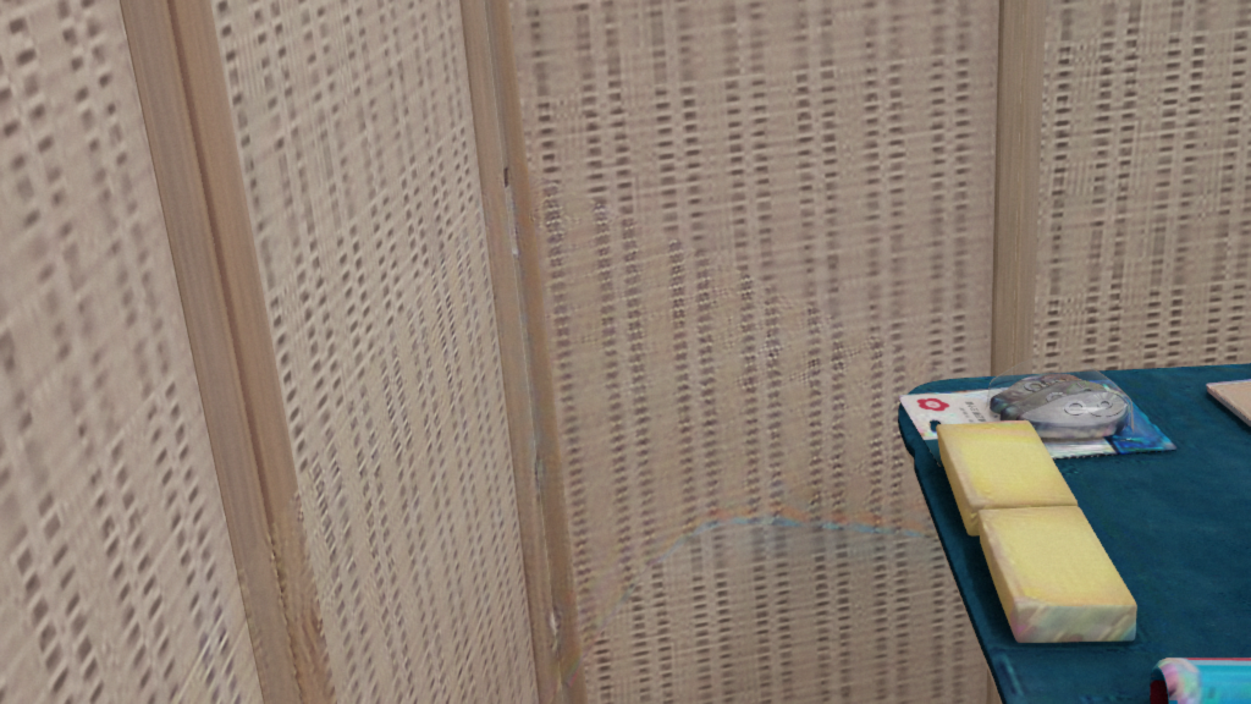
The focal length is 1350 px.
From this photo, how wide is the yellow sponge at 1081,599? Answer in cm. Roughly is fine.

7

Give the depth of the yellow sponge at 1081,599 relative to the camera. Answer in cm. Roughly is fine.

78

